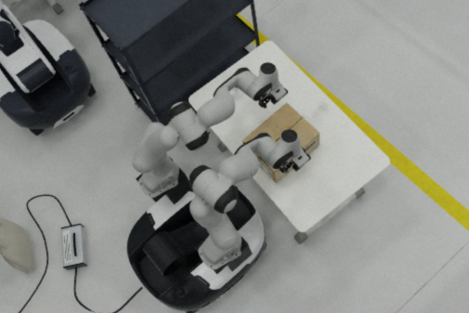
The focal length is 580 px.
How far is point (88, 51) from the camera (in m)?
4.153
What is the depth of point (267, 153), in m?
2.487
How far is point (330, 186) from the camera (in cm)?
289.6
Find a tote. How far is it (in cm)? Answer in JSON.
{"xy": [15, 238], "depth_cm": 338.5}
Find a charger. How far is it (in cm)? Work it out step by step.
Pixel: (77, 255)
Edge pixels: (72, 225), (75, 266)
Size in the image = √((75 - 72)² + (266 - 225)²) = 41 px
Physical size ≈ 25.3 cm
Distance = focal length × physical size / size in the image = 580 × 25.3 / 41 = 357.9 cm
